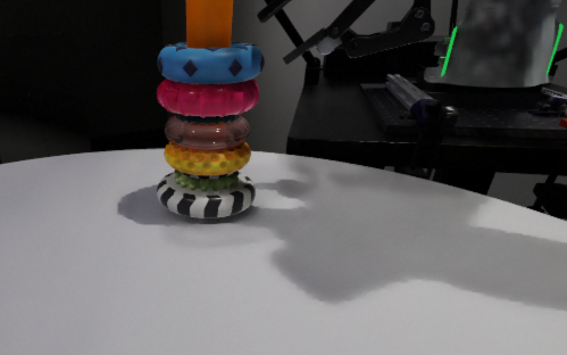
The surface at 438,315 sits 27.0 centimetres from the camera.
The surface at 199,56 lies at a distance from the translucent ring at 209,139 of about 6.8 centimetres.
Between the surface at 543,29 and the blue ring at 188,62, the one that lies farther from the camera is the surface at 543,29.
Between the surface at 423,279 and the surface at 253,333, the object deeper in the scene is the surface at 423,279.
In the real scene, the blue ring at 188,62 and the surface at 438,315 are separated by 26.2 centimetres, point to point.
From the lens, the translucent ring at 209,139 is about 34.5 centimetres away.
